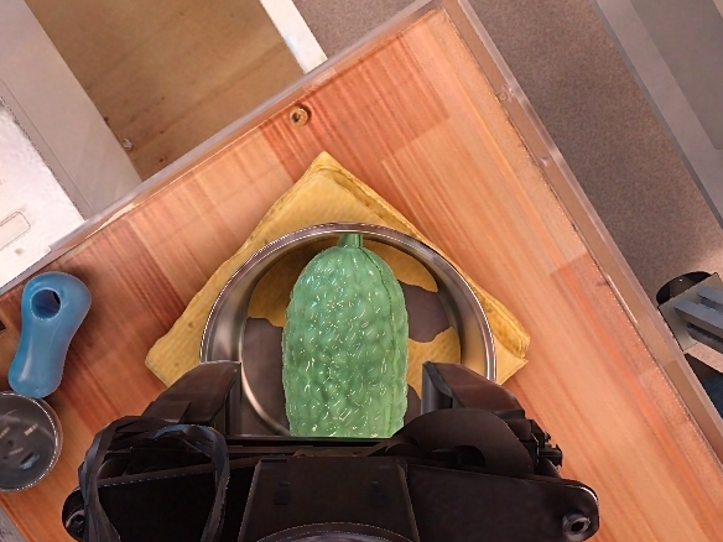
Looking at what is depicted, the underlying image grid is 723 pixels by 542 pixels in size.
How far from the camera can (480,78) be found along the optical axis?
24.7 cm

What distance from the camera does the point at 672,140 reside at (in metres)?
0.580

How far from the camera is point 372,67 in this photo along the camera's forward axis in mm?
245

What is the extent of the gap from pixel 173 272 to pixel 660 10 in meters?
0.435

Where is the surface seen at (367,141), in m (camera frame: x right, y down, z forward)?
(0.002, -0.046, 0.249)

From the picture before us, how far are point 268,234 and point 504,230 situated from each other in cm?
8.6

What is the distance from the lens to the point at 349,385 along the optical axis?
214mm

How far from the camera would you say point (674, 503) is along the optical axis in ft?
0.898

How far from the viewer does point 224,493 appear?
10.1cm

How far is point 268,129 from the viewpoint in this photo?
0.248 meters

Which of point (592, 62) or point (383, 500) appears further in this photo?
point (592, 62)

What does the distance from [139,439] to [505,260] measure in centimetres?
17.5

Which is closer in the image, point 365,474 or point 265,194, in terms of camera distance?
point 365,474

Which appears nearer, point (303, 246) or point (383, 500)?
point (383, 500)

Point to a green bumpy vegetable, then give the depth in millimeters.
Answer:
[369,322], 214 millimeters

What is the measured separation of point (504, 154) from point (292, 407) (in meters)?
0.116

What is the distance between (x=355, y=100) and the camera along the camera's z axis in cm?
24.7

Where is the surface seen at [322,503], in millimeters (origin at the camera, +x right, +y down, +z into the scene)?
(-6, 38, 114)
